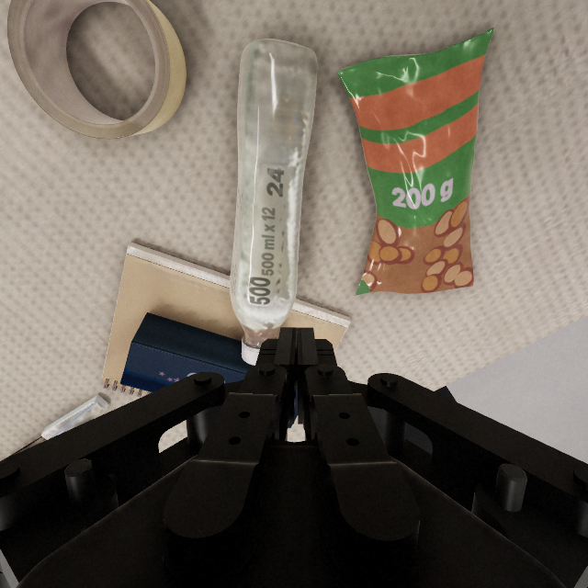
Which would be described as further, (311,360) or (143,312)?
(143,312)

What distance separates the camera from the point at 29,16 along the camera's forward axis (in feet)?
0.698

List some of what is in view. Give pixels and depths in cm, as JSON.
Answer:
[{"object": "clear plastic bottle", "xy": [270, 176], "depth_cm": 25.7}]

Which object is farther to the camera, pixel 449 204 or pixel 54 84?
pixel 449 204

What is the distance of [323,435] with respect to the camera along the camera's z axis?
0.255ft

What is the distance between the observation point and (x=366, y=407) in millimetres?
87

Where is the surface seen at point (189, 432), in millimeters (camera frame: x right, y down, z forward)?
(-30, 40, 109)

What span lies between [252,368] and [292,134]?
185 millimetres

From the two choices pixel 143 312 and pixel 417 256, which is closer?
pixel 417 256

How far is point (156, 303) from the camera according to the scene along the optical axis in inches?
13.23

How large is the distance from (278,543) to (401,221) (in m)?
0.272

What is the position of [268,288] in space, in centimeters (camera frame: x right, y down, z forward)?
(-1.9, -0.4, 28.7)

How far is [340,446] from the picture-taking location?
0.074 metres

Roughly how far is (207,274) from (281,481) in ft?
0.890

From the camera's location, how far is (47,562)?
0.058 metres

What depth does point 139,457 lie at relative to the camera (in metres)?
0.090

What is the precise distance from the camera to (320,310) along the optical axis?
0.354m
